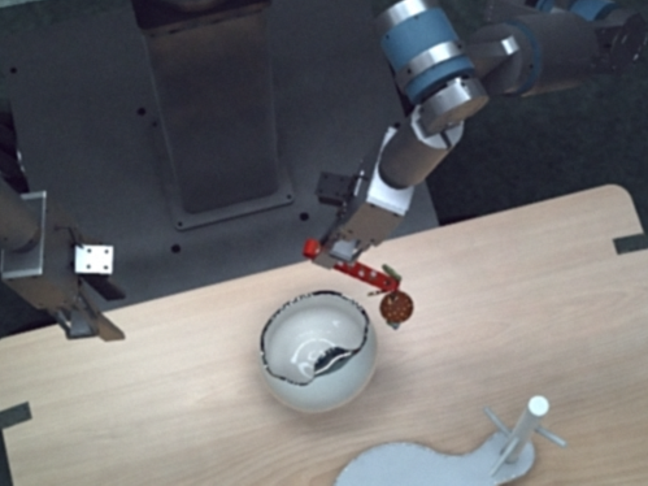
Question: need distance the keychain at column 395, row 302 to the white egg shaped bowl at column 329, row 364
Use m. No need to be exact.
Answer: 0.1 m.

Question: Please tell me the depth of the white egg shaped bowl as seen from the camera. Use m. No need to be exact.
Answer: 1.7 m.

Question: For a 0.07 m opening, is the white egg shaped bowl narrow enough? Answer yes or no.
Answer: No.

